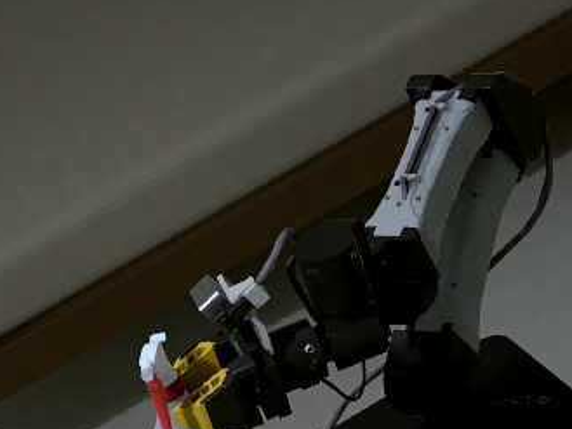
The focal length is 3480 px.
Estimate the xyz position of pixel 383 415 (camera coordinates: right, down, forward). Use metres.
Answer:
(0.096, 0.199, 3.433)

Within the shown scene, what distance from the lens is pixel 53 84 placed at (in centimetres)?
478.1

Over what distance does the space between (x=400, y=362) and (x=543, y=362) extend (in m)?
1.41

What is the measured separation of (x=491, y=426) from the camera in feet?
10.84

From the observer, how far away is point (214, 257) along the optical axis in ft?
15.12

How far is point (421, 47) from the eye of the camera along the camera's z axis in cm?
464.3

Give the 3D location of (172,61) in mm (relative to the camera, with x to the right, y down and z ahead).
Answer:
(-153, -207, 4730)

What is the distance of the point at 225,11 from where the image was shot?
479.8cm

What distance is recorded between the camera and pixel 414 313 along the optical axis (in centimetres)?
314.6

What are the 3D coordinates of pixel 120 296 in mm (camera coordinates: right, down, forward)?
(-216, 107, 4563)

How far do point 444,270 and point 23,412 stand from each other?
5.701 feet

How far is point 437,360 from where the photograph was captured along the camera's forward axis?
10.598 ft

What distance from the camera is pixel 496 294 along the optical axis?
4.80 meters

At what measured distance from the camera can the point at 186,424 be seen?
309.3 cm
